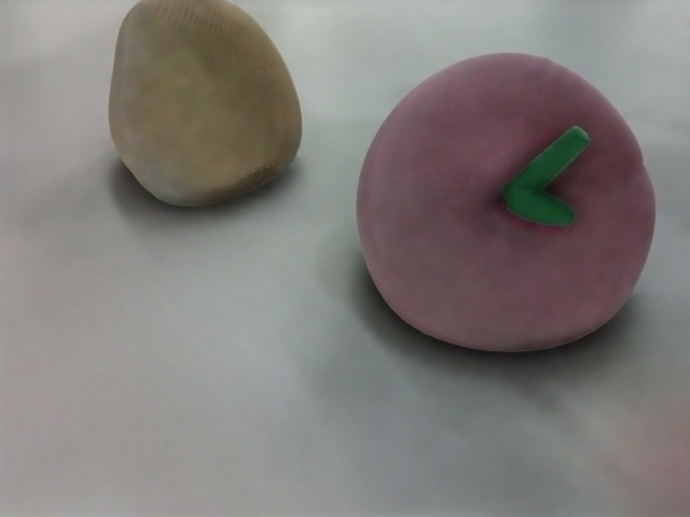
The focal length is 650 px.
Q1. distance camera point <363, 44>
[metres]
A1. 0.285 metres

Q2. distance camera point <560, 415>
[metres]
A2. 0.127 metres

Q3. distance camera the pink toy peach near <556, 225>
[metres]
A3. 0.128 metres

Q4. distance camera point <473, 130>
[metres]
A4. 0.131 metres

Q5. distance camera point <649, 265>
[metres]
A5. 0.165 metres

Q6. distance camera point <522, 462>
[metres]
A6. 0.118 metres

